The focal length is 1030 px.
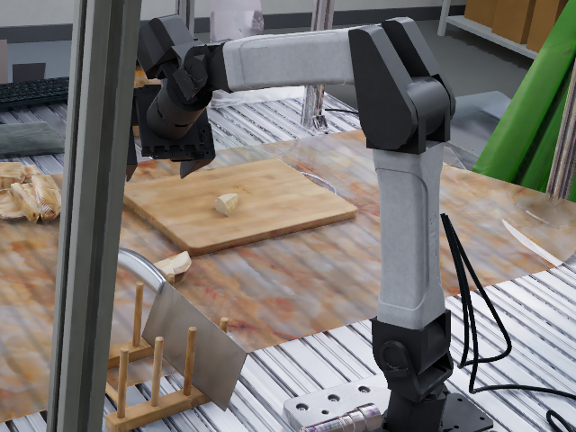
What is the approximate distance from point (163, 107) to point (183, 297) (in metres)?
0.230

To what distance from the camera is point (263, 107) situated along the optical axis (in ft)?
7.116

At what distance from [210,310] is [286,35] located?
442mm

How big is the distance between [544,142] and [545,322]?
170.4cm

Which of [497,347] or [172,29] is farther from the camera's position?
[497,347]

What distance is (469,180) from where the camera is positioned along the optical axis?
6.196 feet

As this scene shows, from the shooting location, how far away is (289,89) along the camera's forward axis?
2285 millimetres

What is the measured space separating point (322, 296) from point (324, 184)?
15.80 inches

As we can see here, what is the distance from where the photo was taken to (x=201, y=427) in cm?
116.9

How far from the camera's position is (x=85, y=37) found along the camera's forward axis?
59.2 centimetres

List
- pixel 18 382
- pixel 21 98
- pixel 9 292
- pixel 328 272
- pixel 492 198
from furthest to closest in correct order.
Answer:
pixel 21 98 → pixel 492 198 → pixel 328 272 → pixel 9 292 → pixel 18 382

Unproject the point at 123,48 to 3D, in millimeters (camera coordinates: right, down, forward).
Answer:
(-96, -98, 599)

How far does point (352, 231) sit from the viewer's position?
5.489 ft

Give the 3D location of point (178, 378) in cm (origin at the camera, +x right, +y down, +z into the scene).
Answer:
(-13.3, 19.7, 124.9)

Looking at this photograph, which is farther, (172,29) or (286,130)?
(286,130)

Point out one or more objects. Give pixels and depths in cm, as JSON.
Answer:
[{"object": "wooden rack", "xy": [124, 354], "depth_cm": 110.3}, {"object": "wooden cutting board", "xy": [188, 218], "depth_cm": 161.2}]

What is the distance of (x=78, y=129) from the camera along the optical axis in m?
0.616

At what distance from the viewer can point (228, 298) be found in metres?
1.435
